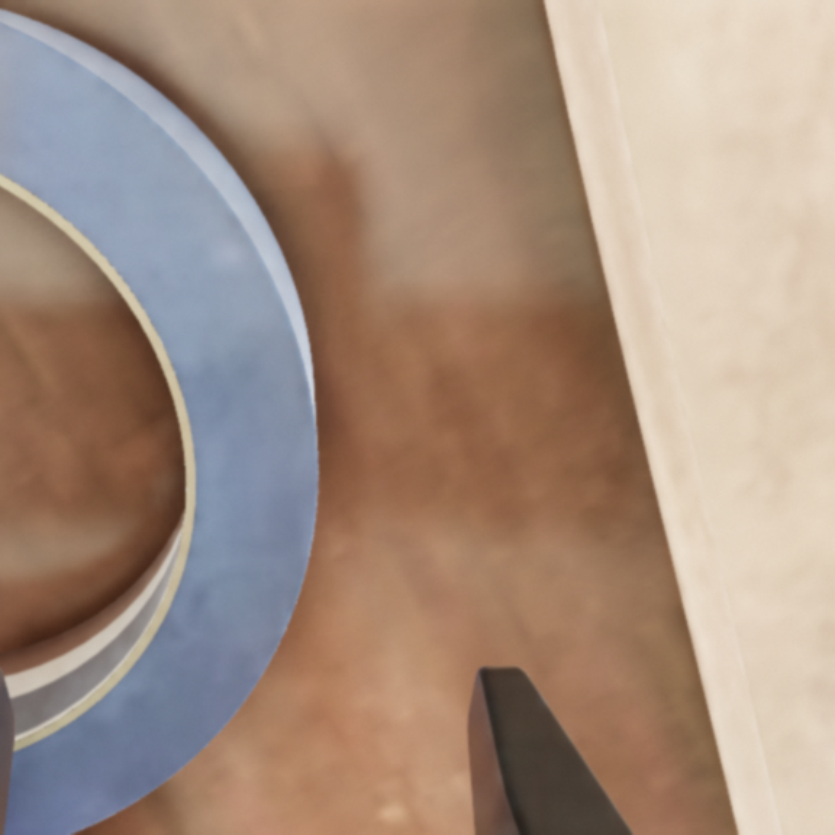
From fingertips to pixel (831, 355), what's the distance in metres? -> 0.092
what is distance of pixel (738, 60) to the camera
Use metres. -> 0.136
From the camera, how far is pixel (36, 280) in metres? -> 0.152
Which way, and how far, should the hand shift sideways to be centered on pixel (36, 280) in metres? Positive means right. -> -0.029
